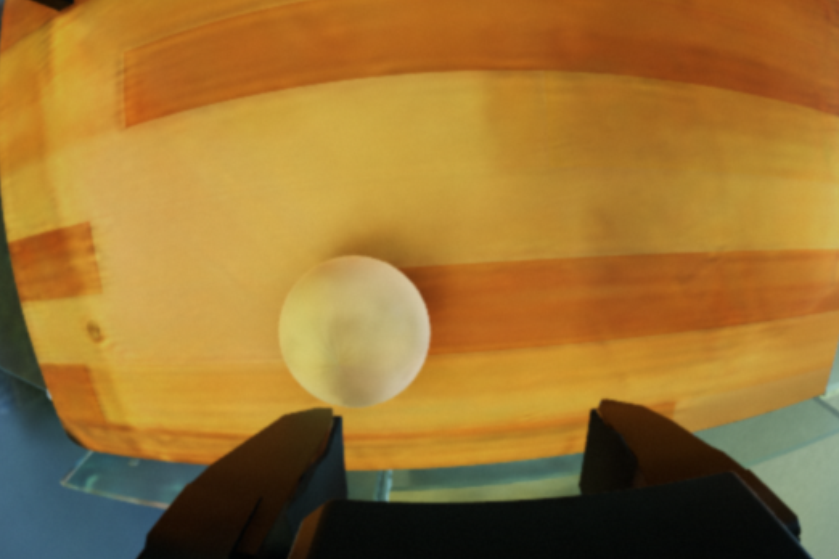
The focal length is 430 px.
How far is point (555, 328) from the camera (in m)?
0.140
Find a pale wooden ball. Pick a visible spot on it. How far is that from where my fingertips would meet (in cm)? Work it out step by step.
Where the fingertips would meet: at (466, 441), depth ≈ 9.0 cm
Pale wooden ball: at (335, 349), depth ≈ 9.6 cm
Forward = object depth − fingertip depth = 9.6 − 9.0 = 0.6 cm
Right of the fingertips ≈ -3.0 cm
Down from the fingertips ≈ -1.9 cm
Straight-line distance = √(forward² + right² + down²) = √(0.6² + (-3.0)² + (-1.9)²) = 3.6 cm
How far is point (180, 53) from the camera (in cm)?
11.0
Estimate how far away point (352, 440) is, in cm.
15.2
